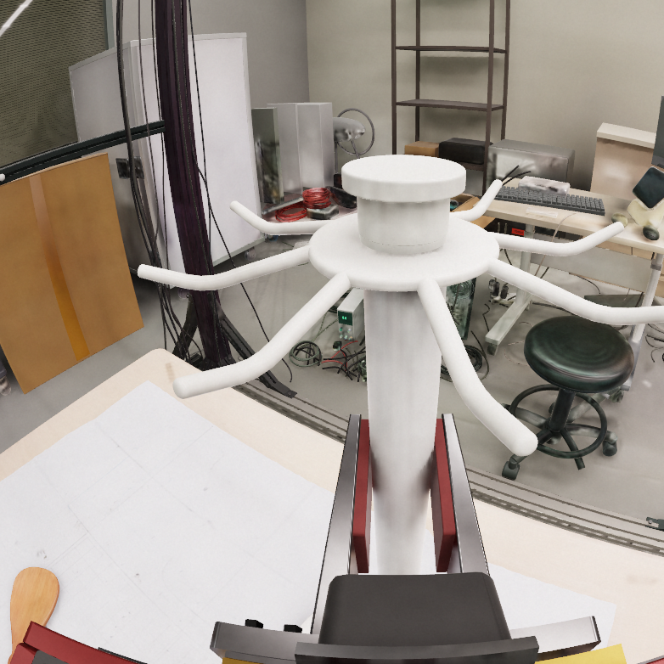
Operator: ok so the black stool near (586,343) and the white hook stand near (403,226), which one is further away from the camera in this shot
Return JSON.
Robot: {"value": "black stool"}
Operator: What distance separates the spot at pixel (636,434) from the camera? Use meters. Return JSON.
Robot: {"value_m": 1.268}
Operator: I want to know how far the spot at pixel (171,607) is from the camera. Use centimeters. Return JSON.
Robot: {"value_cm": 41.3}
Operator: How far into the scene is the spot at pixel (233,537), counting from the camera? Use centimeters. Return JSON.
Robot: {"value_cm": 49.3}
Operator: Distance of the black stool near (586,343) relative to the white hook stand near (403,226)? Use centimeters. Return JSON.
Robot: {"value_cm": 116.1}
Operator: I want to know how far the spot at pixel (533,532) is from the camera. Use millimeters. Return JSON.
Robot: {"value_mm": 470}
